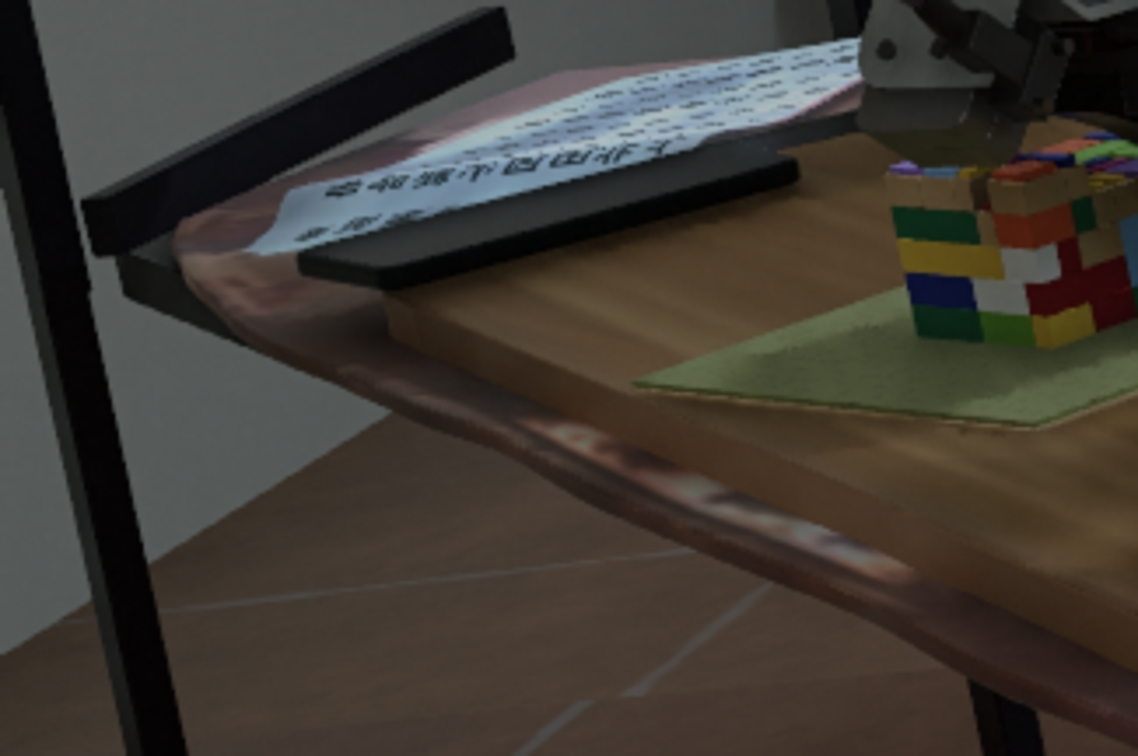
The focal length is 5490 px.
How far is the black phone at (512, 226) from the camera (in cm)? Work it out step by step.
Real span ≈ 16.8 cm
Opposite edges: (312, 279), (791, 155)
Span in pixels = √((791 − 312)² + (279 − 155)²) = 495 px
Depth = focal length × real span / span in pixels = 5490 × 16.8 / 495 = 186.3 cm
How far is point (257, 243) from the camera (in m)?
2.074
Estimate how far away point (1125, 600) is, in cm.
127.6
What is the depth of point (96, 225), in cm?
215.0
